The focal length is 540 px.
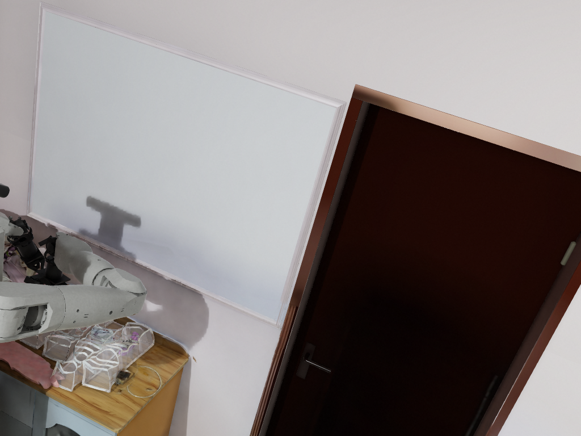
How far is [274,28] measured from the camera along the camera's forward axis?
165.4 cm

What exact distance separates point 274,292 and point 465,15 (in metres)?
1.085

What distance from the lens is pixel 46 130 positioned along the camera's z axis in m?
2.074

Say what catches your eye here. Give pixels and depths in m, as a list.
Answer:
- clear organizer (104, 374): 1.860 m
- pink cloth (34, 370): 1.873 m

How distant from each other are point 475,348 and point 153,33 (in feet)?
5.044

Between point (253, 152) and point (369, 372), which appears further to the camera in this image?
point (369, 372)

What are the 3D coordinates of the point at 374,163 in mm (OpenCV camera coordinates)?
(282, -181, 1805)

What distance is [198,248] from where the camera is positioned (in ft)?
6.550

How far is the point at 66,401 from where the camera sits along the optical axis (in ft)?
5.927

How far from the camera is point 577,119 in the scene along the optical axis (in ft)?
4.746

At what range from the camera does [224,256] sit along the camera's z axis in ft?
6.454

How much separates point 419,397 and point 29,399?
55.13 inches

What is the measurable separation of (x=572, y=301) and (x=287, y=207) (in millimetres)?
918

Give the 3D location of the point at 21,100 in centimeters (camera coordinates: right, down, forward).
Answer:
(-103.6, -45.3, 207.4)

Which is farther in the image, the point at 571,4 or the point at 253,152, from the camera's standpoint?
the point at 253,152

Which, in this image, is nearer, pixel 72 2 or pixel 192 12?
pixel 192 12

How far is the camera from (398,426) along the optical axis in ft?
6.837

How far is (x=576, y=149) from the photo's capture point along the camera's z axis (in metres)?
1.469
